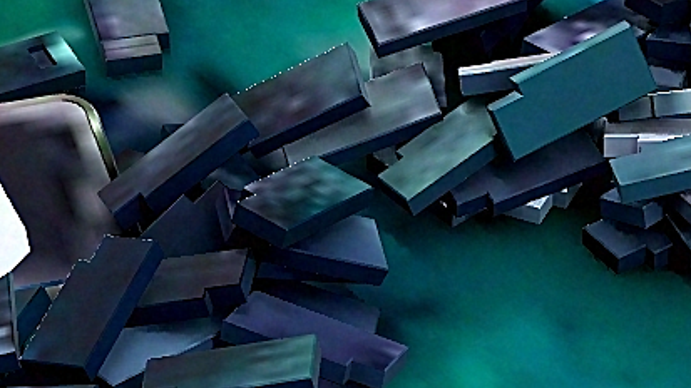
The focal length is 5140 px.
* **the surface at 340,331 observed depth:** 1.25 m.
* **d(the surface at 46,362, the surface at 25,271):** 0.07 m.
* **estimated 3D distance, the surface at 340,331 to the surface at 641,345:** 0.08 m.
